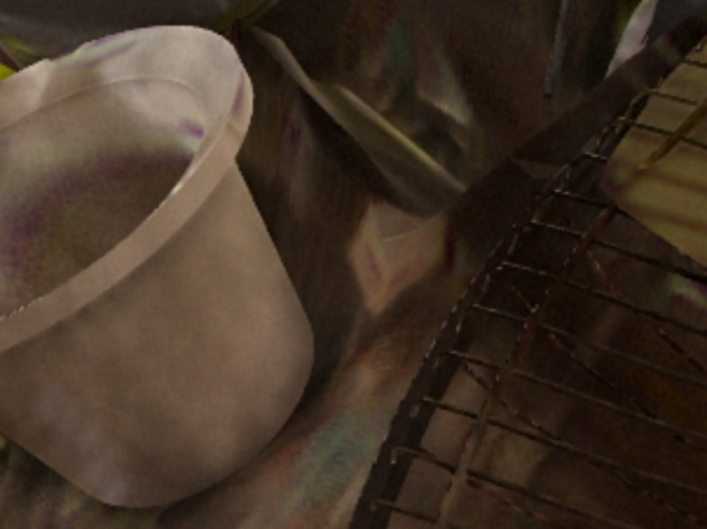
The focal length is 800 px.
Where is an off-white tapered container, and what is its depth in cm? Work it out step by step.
Pixel: (129, 211)
Edges: (25, 68), (133, 507)
Apparent span = sqrt((133 - 25)**2 + (507 - 68)**2) = 452 px
Real span ~ 15.9 cm
Depth = focal length * real span / apparent span = 800 * 15.9 / 452 = 28.1 cm
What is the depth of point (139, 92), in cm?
27.5
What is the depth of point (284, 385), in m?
0.268
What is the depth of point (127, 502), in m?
0.268
